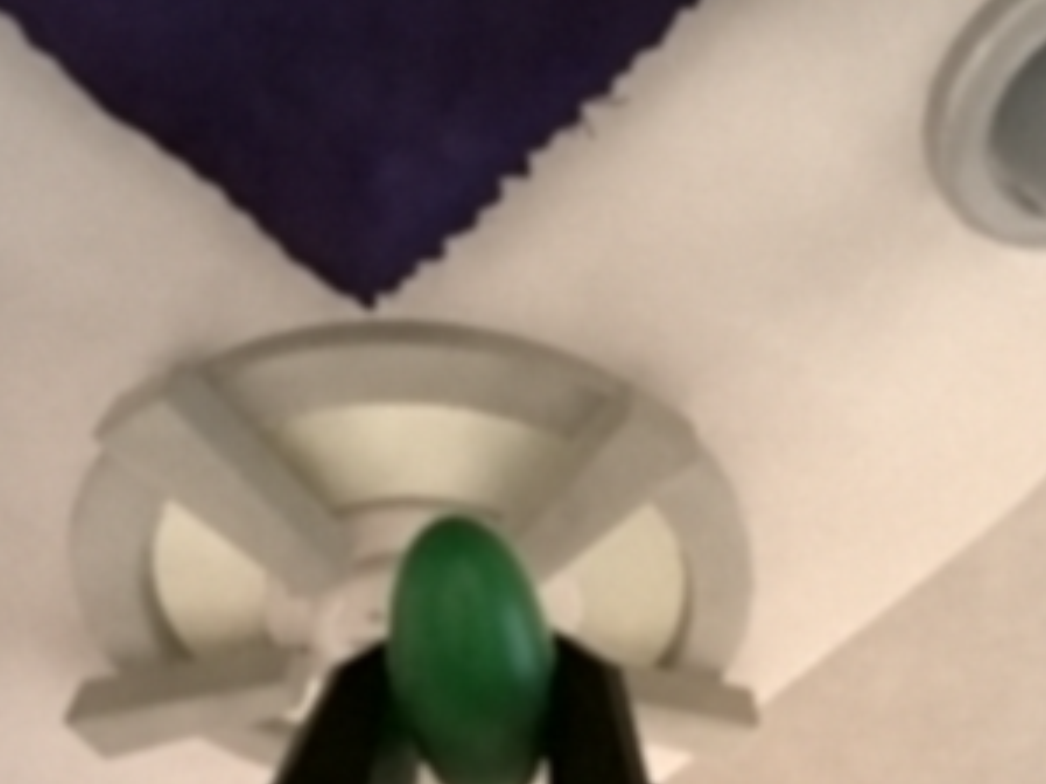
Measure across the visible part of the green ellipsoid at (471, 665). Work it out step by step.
True size ≈ 1.9 cm
Endpoints: (388, 665), (552, 665)
Size in the image = 552 - 388 = 164 px
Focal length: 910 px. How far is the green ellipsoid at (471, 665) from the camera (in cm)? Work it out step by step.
Distance from the camera = focal length * true size / size in the image = 910 * 1.9 / 164 = 10.5 cm
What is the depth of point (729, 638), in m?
0.18
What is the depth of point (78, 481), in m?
0.16
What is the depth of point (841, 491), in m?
0.17
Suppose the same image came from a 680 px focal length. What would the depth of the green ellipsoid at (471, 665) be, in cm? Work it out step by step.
Distance from the camera = focal length * true size / size in the image = 680 * 1.9 / 164 = 7.9 cm
